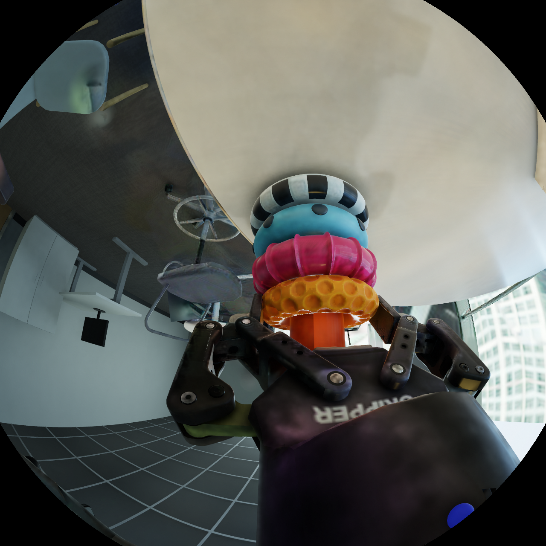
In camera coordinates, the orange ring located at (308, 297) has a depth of 118 millimeters.
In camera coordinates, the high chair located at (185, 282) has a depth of 1180 millimeters.
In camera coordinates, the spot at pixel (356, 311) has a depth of 121 millimeters.
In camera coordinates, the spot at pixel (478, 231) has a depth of 188 millimeters.
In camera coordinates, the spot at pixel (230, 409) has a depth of 63 millimeters.
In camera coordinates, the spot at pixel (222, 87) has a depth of 90 millimeters.
